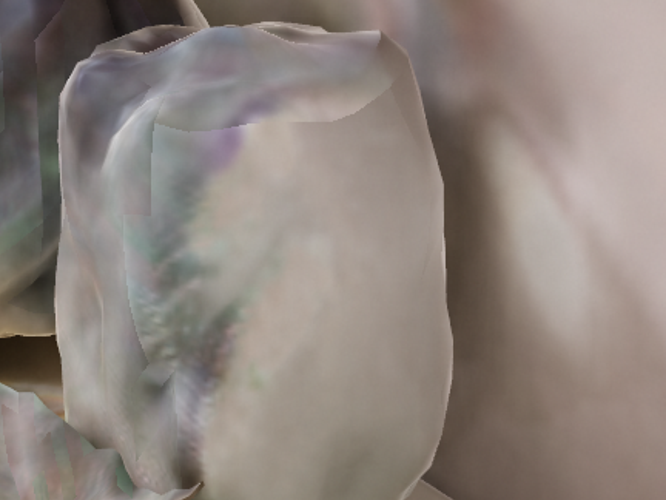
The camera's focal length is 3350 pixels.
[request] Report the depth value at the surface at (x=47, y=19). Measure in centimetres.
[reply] Approximately 77.4 cm
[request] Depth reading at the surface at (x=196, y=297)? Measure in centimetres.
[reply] Approximately 71.0 cm
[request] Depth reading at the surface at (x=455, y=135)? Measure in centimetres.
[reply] Approximately 75.9 cm
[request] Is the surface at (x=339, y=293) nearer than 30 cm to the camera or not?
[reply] No
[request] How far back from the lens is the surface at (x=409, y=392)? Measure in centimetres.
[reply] Approximately 73.7 cm
